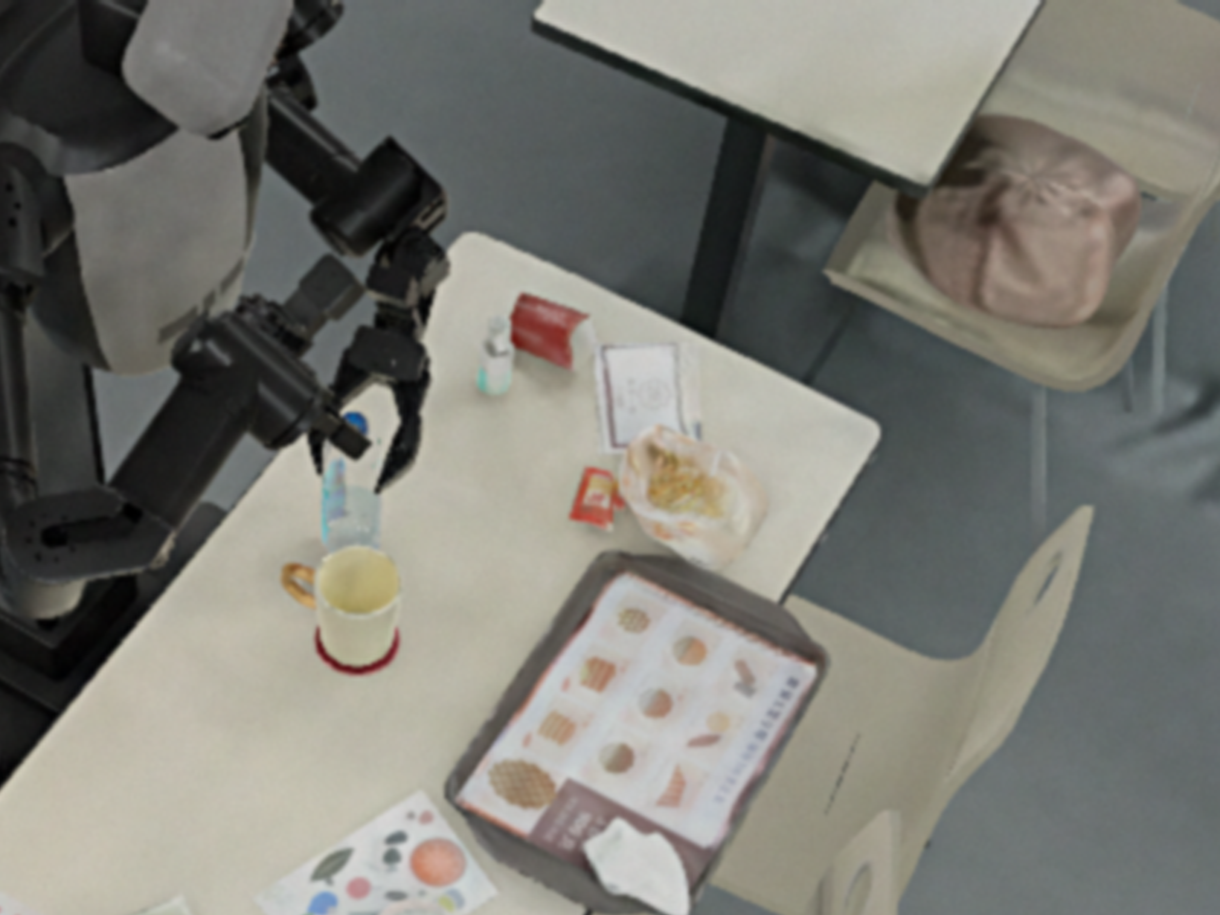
**narrower than 0.1m, the paper food bag located at (x=721, y=524)?**
no

**Any idea how wide the printed tray liner is, in metres?**
approximately 0.26m

